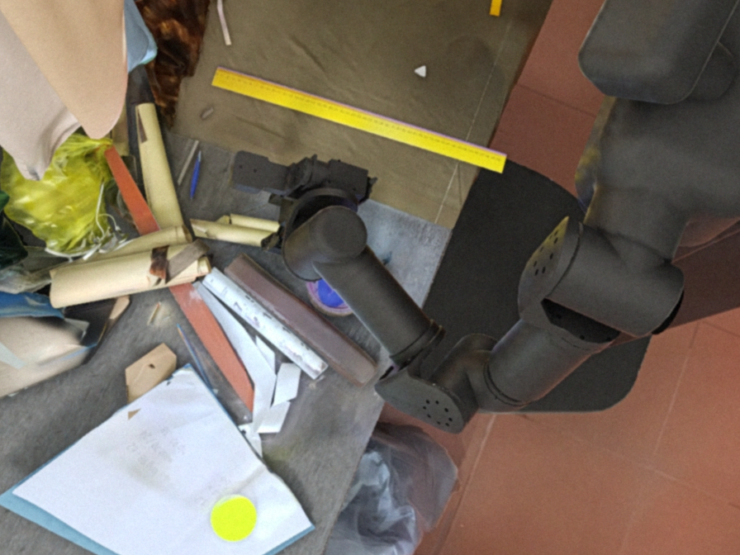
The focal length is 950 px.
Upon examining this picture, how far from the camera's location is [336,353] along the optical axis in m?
1.50

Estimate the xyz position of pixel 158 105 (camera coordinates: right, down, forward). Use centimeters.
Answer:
(-35.4, -28.9, 158.2)

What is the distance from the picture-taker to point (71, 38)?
1001 millimetres

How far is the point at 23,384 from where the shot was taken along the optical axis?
4.730 ft

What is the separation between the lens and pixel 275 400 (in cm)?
150.0

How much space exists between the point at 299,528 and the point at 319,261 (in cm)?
47.2

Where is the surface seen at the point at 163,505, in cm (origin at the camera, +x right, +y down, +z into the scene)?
(-31.3, 34.7, 143.7)

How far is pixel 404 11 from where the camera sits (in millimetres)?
1661

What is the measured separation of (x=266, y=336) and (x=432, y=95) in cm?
50.6

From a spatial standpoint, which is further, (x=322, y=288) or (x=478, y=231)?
(x=478, y=231)

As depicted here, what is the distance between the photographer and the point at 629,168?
38.58 inches

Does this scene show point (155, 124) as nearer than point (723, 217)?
No

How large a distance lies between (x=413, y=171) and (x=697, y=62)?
0.75 meters

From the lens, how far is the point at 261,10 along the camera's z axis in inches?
64.48

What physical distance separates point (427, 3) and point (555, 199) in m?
0.69

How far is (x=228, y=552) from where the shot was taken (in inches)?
56.47

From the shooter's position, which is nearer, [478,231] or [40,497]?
[40,497]
